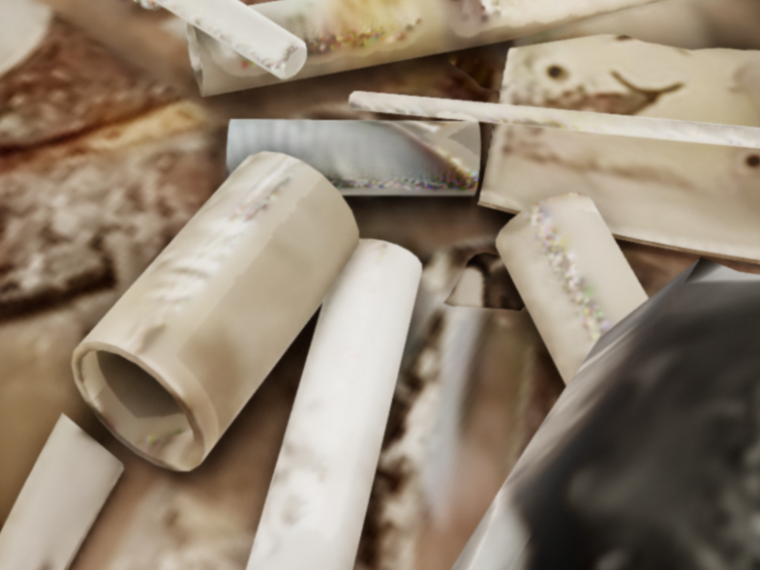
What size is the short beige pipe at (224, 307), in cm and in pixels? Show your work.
Real span ~ 6.6 cm
Edge pixels: (112, 434), (333, 186)
Span in the image = sqrt((333 - 112)**2 + (434 - 186)**2) = 332 px
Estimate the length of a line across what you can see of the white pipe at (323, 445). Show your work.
Real span ~ 1.9 cm
Edge pixels: (284, 434), (377, 461)
Span in the image = sqrt((377 - 284)**2 + (461 - 434)**2) = 97 px
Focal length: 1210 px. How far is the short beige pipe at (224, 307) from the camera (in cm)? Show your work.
Distance from the camera = focal length * real span / span in the image = 1210 * 6.6 / 332 = 24.1 cm
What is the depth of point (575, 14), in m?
0.314
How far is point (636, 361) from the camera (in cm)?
16.6
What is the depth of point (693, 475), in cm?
14.1
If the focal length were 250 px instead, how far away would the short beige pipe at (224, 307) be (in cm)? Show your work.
Distance from the camera = focal length * real span / span in the image = 250 * 6.6 / 332 = 5.0 cm
